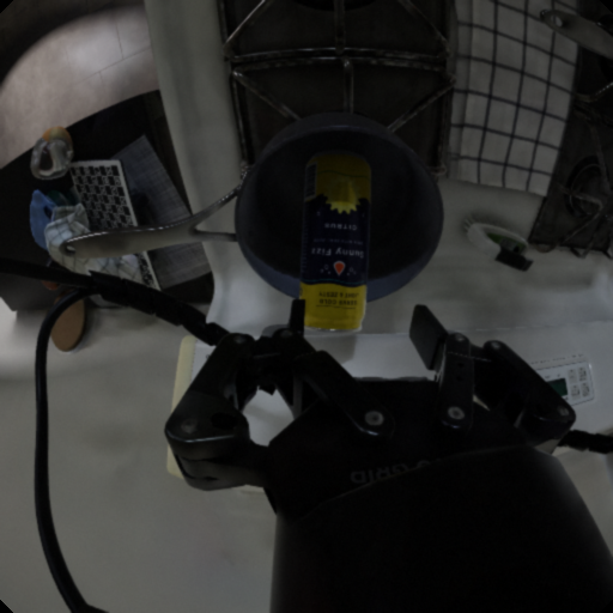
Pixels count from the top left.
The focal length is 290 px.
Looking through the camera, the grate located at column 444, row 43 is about 16 cm away.
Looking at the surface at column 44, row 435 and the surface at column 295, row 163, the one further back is the surface at column 295, row 163.
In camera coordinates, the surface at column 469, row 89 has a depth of 20 cm.
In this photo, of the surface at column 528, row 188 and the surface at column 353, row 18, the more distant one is the surface at column 528, row 188.
